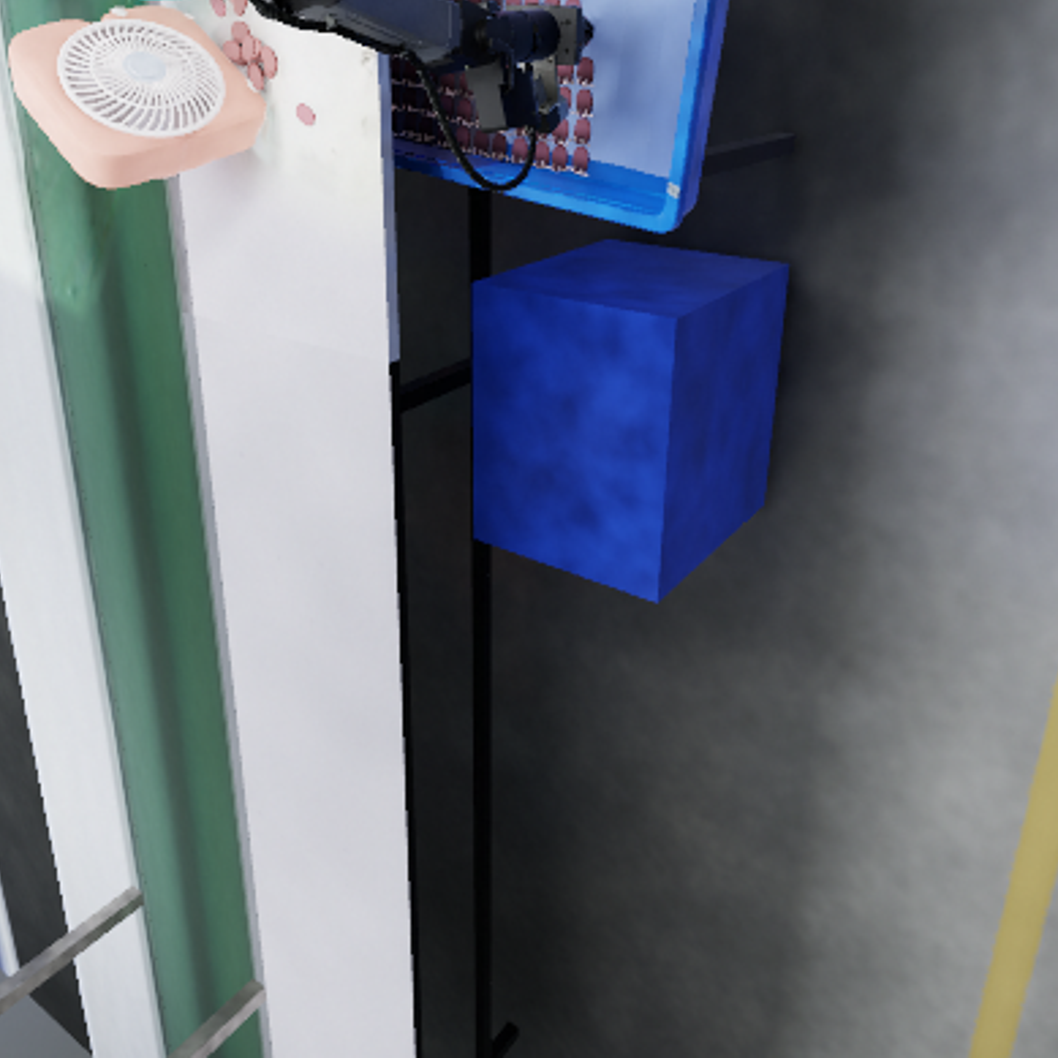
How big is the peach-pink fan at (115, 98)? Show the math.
Real size ≈ 26.4 cm
Edge pixels: (33, 118), (236, 70)
Apparent size = √((236 − 33)² + (118 − 70)²) = 209 px
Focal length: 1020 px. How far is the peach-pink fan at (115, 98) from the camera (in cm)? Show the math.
Depth = focal length × real size ÷ apparent size = 1020 × 26.4 ÷ 209 = 128.8 cm
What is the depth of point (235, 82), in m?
1.355
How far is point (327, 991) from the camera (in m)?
1.950
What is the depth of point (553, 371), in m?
1.582
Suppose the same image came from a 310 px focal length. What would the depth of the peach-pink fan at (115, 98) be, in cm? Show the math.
Depth = focal length × real size ÷ apparent size = 310 × 26.4 ÷ 209 = 39.2 cm
